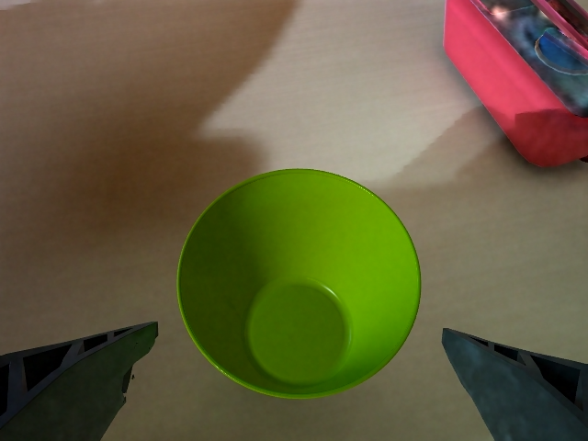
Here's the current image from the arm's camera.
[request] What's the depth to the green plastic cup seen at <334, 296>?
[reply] 206 mm
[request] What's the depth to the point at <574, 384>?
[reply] 80 mm
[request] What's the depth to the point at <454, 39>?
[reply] 268 mm
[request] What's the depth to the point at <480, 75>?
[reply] 255 mm
